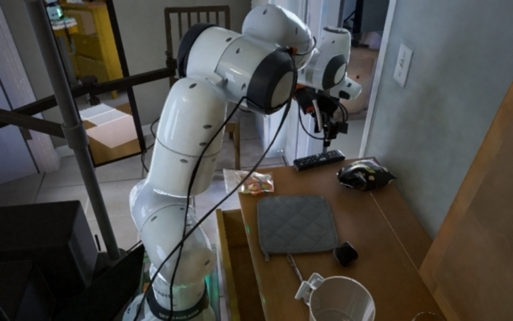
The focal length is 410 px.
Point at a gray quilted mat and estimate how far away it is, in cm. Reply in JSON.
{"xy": [277, 215], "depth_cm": 114.5}
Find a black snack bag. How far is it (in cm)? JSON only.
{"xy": [367, 180], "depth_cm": 123.2}
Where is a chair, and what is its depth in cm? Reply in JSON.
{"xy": [190, 9], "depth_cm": 233.5}
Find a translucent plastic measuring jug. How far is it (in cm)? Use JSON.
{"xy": [346, 299], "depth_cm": 87.6}
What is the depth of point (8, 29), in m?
2.156
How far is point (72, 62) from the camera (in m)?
2.364
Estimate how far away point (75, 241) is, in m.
1.024
